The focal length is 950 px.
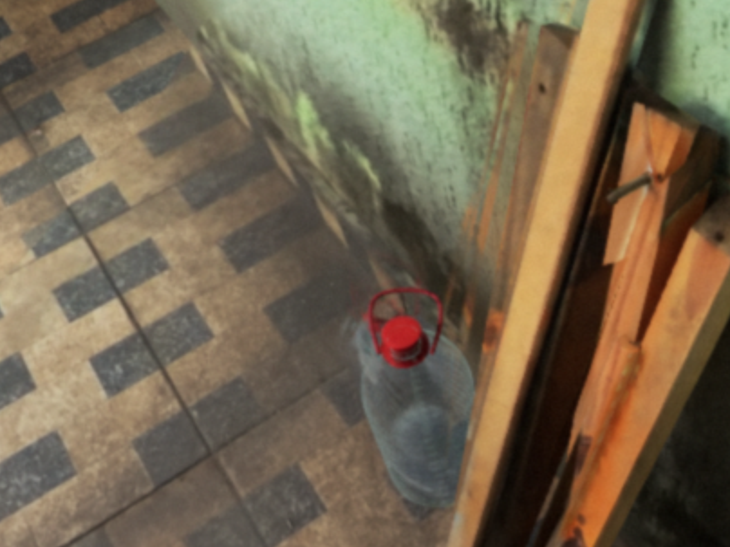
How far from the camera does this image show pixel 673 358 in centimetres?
69.5

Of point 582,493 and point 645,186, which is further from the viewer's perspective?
point 582,493

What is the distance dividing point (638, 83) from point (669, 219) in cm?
9.5

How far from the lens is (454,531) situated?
107.3 centimetres

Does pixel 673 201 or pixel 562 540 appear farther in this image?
pixel 562 540

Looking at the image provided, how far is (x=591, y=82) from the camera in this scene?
646 millimetres

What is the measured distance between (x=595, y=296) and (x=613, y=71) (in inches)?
7.78

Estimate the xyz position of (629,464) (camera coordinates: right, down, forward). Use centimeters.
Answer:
(21.9, 15.8, 78.0)

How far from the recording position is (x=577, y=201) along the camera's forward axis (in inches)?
27.54

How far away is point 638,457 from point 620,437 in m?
0.021

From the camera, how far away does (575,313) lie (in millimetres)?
782

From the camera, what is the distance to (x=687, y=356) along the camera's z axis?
686mm

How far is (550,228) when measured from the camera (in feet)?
2.424

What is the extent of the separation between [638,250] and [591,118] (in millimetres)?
101

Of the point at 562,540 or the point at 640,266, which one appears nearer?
the point at 640,266

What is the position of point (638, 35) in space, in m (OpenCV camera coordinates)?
(0.177, -0.154, 0.608)

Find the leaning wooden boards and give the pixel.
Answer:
[680,340]

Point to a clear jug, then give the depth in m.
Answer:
(409, 387), 1.147 m

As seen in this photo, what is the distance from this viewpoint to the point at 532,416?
912 mm
